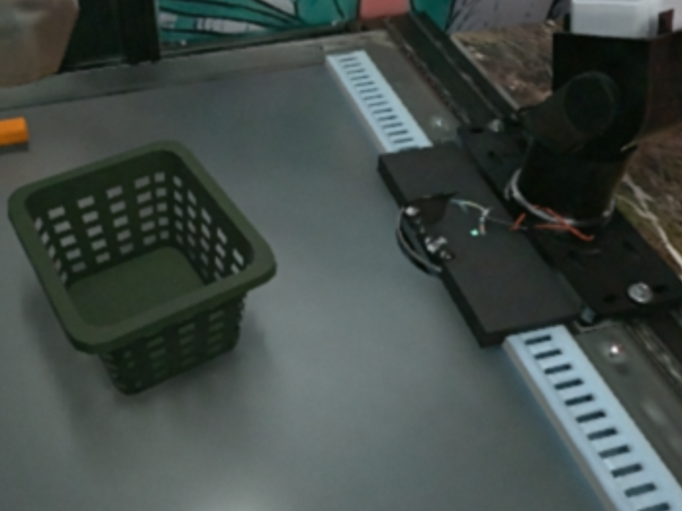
Depth reading at the surface at column 428, row 42? Reply in plain English.
Answer: Estimated at 696 mm.
From where this photo was taken, how far away is the surface at column 635, row 120? Reply in plain English.
Answer: Looks like 393 mm.
Camera-to-surface at column 161, row 325 range? Reply in plain English.
Answer: It's 333 mm away.
Tell me how far into the scene the surface at column 571, row 16 sits, measured from the camera. Reply in plain English.
Answer: Somewhere near 410 mm.
Determine whether the surface at column 242, row 38 is positioned at a distance of less than 1000 mm from the camera. Return a boolean.
Answer: True
The surface at column 453, row 163 — depth? Reply in plain English.
Answer: The depth is 545 mm.
What's the distance from my viewpoint to the surface at column 553, row 120? Reply in plain English.
Answer: That's 433 mm.
Based on this photo, what's the distance between the surface at column 428, row 42 and the surface at column 242, row 38? Reply in plain English.
Answer: Around 182 mm.
